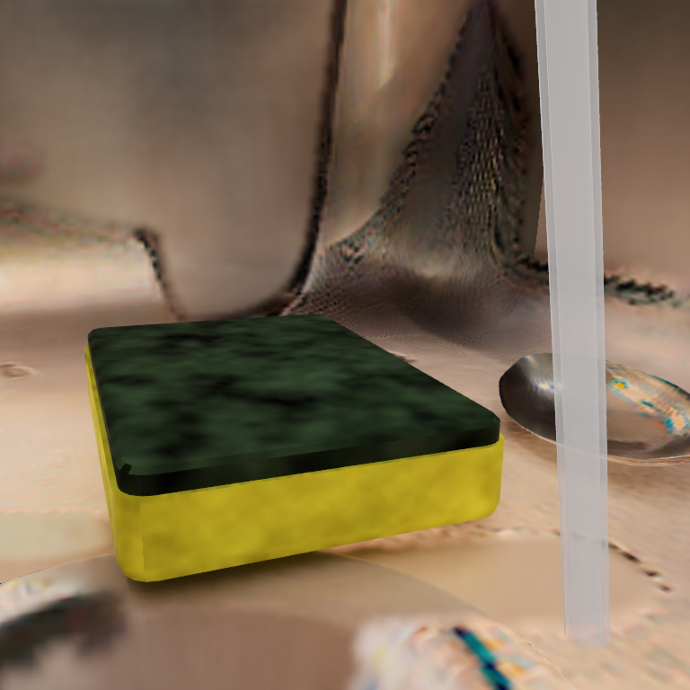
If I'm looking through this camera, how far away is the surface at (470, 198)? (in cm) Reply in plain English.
The surface at (470, 198) sits about 30.9cm away.

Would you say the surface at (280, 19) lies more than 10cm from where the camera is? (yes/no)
Yes.

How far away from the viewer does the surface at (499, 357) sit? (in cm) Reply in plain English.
Estimated at 25.6cm.

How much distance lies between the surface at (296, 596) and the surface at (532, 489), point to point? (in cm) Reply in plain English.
6.2cm or so.

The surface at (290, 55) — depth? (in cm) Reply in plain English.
Depth: 29.4cm.

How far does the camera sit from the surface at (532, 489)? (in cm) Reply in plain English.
It's about 15.6cm away.

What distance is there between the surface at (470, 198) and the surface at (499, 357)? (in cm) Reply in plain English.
It comes to 8.6cm.

